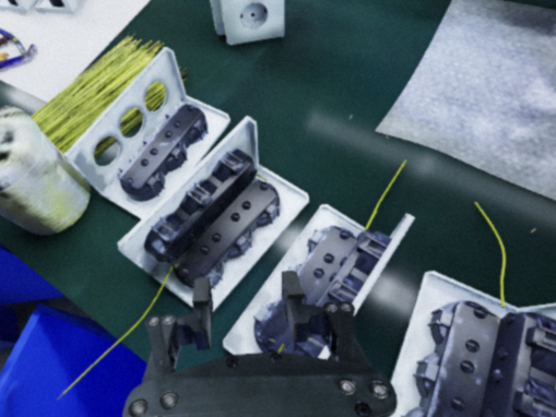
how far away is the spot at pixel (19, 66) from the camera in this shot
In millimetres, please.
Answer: The spot at pixel (19, 66) lies at roughly 522mm from the camera.
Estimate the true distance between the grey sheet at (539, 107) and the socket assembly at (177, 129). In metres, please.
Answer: The segment joining the grey sheet at (539, 107) and the socket assembly at (177, 129) has a length of 0.430m.
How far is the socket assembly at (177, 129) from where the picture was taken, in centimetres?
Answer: The depth of the socket assembly at (177, 129) is 42.0cm.
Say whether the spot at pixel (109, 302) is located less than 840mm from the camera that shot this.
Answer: yes
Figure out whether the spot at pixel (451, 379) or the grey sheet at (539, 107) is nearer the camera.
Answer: Weighing the grey sheet at (539, 107) against the spot at pixel (451, 379) for camera distance, the nearer is the spot at pixel (451, 379).
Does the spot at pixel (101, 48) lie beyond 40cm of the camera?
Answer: yes
